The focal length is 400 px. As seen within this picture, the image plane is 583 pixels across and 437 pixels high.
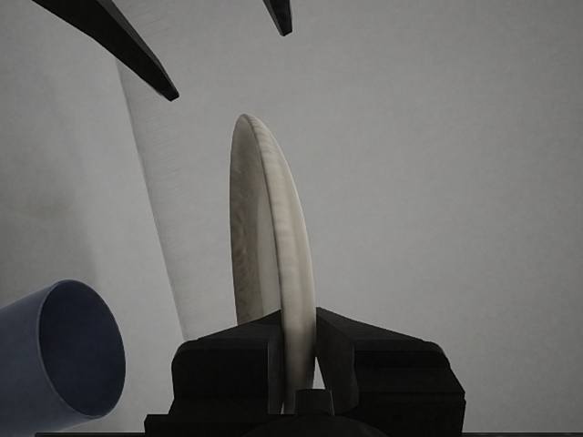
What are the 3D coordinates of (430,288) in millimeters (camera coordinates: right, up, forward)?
(222, -111, 635)

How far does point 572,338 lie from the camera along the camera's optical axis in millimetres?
588

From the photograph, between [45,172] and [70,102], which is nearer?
[45,172]

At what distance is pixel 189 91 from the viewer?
819 mm

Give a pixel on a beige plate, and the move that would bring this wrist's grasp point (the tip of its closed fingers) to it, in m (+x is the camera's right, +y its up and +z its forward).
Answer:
(285, 268), offset (-0.008, 0.028, -0.053)

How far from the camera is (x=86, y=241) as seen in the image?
469mm

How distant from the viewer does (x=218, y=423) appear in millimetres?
111

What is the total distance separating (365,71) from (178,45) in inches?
16.12

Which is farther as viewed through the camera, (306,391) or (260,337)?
(260,337)

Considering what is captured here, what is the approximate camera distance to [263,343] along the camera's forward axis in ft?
0.400

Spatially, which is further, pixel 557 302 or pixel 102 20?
pixel 557 302

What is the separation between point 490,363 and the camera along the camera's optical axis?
590mm

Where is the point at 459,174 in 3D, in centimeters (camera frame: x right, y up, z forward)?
(29.2, 7.7, 69.0)

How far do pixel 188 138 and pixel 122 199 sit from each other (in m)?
0.214

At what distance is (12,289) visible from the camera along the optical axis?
0.329m

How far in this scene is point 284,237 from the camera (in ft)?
0.493

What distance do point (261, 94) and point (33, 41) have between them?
390 millimetres

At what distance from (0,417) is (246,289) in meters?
0.176
